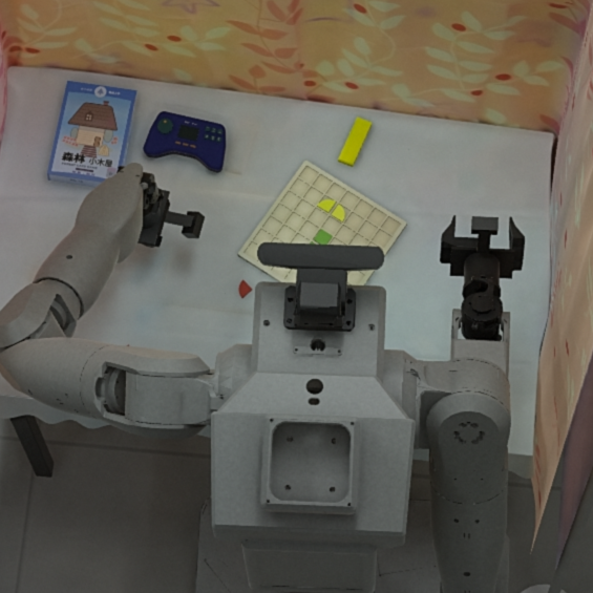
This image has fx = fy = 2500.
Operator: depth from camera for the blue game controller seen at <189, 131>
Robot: 4.53 m
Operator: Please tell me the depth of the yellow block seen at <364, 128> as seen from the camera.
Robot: 4.56 m
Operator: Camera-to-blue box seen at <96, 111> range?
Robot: 4.56 m
